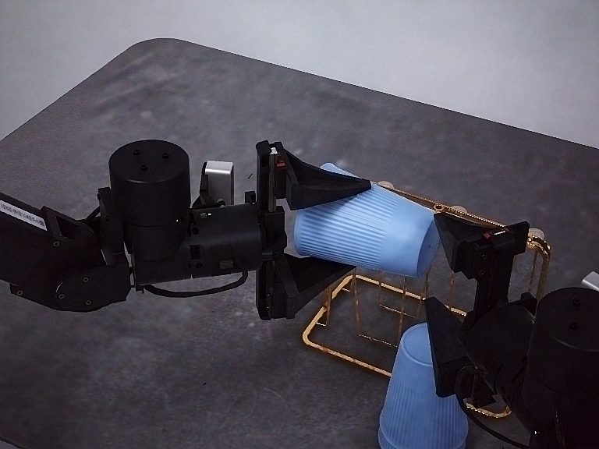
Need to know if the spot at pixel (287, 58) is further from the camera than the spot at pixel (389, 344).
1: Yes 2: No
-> 1
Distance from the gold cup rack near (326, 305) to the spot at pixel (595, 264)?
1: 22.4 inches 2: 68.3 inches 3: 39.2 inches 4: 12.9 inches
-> 4
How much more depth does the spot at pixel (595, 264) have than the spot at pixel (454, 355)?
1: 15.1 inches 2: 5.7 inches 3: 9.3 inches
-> 1
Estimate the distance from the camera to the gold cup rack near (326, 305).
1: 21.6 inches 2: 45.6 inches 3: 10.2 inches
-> 2
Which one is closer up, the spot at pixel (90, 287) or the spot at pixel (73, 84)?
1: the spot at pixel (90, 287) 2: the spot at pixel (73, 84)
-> 1
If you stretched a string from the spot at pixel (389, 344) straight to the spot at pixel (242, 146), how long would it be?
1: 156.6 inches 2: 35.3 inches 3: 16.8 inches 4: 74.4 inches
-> 3
